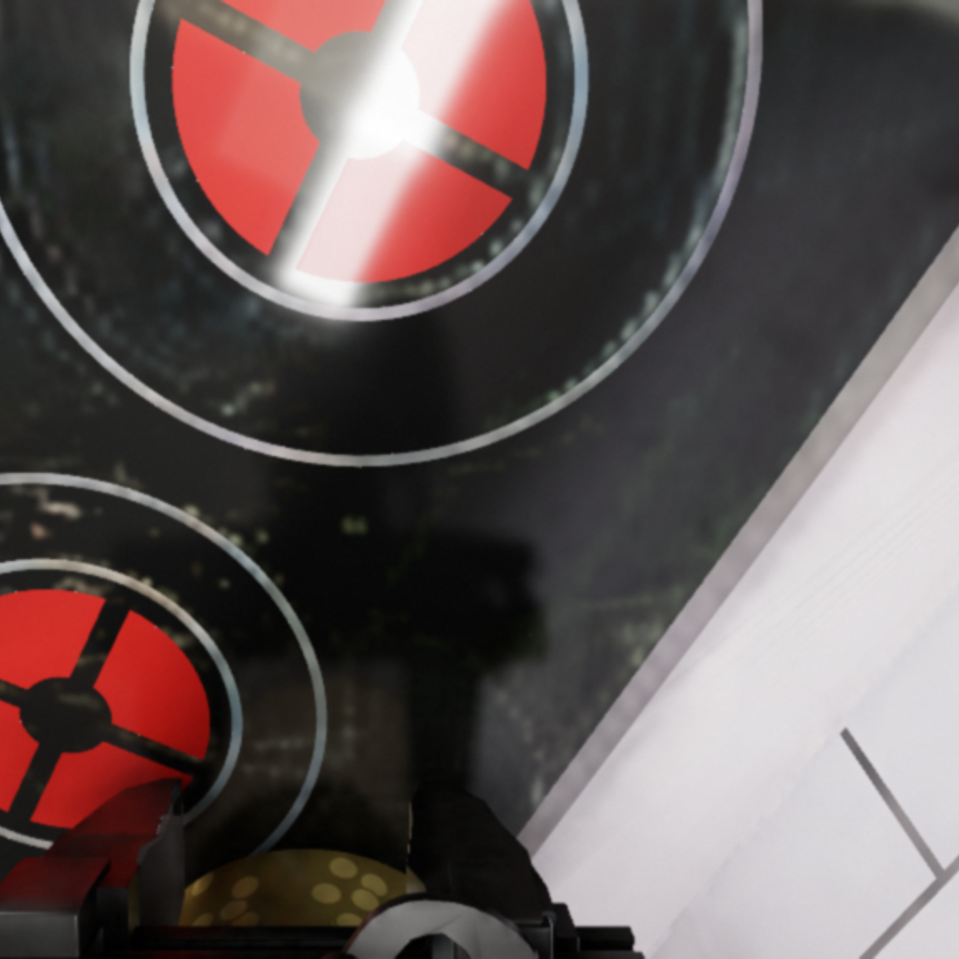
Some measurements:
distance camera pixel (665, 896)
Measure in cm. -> From the viewpoint of this photo, pixel (665, 896) is 19.7 cm away.
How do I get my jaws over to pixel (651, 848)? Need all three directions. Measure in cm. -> Seen from the gripper's frame, the fingertips reach pixel (651, 848) by moving 6.7 cm right, 0.7 cm down and 1.4 cm forward.
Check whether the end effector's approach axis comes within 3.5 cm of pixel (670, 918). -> no
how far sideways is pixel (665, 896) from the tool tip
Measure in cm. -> The side-to-side move that centers the gripper on pixel (665, 896) is 7.1 cm right.
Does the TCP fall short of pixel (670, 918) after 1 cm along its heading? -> yes
